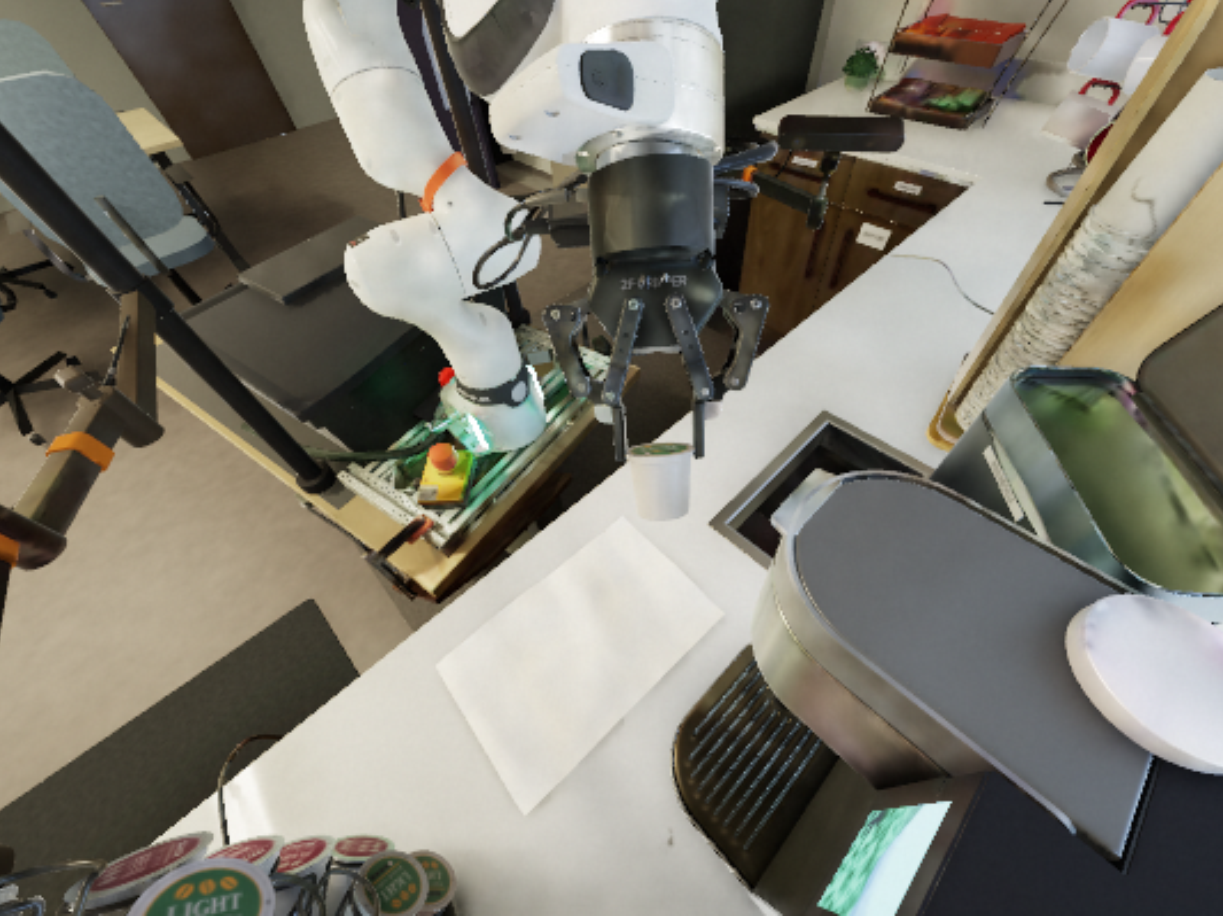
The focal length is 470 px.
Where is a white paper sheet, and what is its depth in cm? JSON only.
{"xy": [581, 673], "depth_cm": 51.1}
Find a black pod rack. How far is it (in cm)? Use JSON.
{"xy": [81, 898], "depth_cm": 18.3}
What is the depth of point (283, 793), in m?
0.464
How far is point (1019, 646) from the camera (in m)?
0.208
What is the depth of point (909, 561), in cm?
23.5
